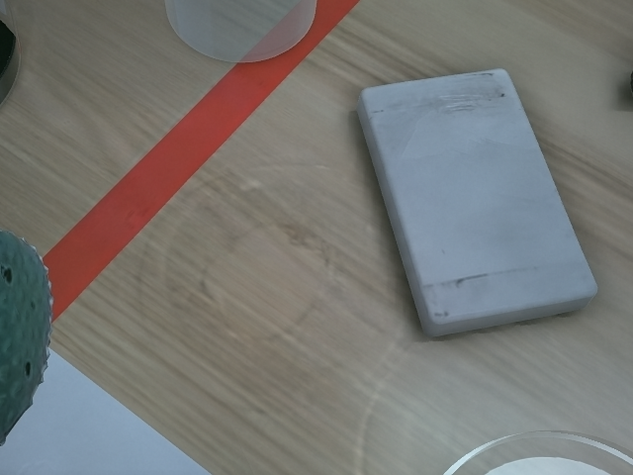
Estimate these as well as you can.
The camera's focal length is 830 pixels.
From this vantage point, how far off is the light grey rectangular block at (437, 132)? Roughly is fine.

about 12 in

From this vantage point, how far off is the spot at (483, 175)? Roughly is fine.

about 12 in

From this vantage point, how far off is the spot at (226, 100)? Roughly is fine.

about 13 in

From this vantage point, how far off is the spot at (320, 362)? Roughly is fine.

about 11 in

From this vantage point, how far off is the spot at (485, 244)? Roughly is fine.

about 12 in

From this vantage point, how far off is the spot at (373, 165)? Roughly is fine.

about 13 in

